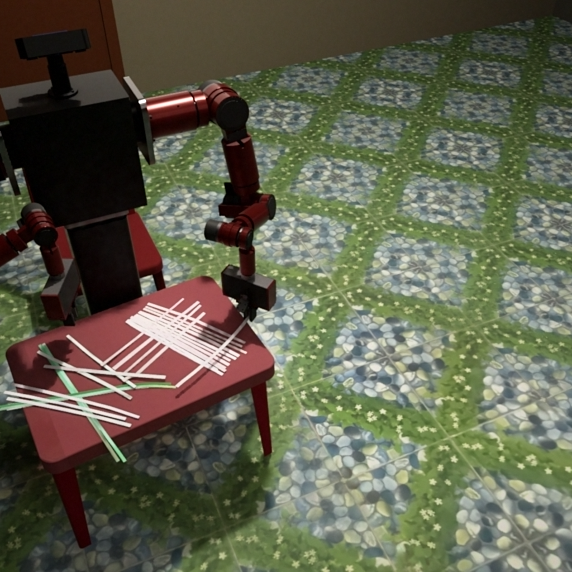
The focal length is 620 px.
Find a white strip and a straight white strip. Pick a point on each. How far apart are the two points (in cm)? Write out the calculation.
White strip: pixel (66, 368), depth ≈ 167.5 cm
Straight white strip: pixel (85, 409), depth ≈ 157.6 cm
Offset across the image ≈ 12.3 cm
Depth offset = 167.5 − 157.6 = 9.9 cm
Straight-line distance = √(offset across the image² + depth offset²) = √(12.3² + 9.9²) = 15.8 cm
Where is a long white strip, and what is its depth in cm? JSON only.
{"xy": [38, 390], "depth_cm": 162.1}
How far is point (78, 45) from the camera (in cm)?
140.7
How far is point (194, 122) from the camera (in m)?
1.678
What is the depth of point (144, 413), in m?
1.574
